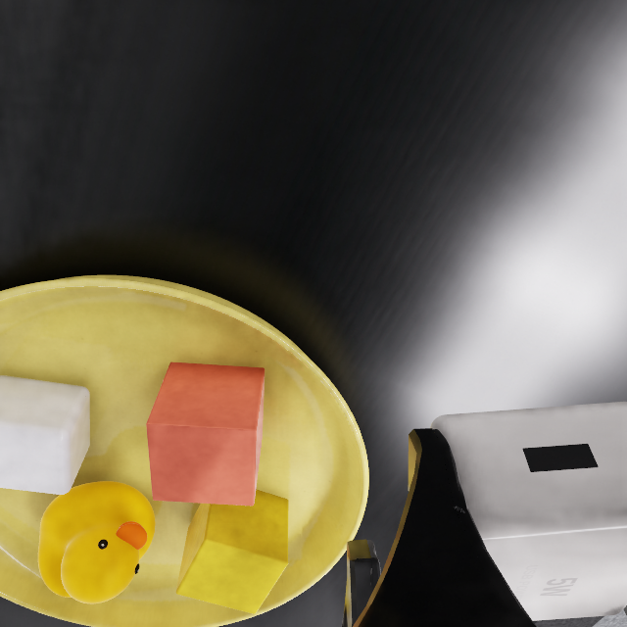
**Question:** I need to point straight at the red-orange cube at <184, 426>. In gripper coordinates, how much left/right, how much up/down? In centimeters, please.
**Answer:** Left: 8.7 cm, then down: 2.9 cm

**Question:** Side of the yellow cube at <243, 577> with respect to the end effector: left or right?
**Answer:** Left

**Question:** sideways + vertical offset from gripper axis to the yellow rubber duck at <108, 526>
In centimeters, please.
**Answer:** Left: 12.5 cm, then down: 8.7 cm

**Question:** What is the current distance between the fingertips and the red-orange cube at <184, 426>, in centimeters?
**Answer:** 11.1 cm

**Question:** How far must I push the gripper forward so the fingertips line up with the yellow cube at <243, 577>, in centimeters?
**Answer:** 7.9 cm

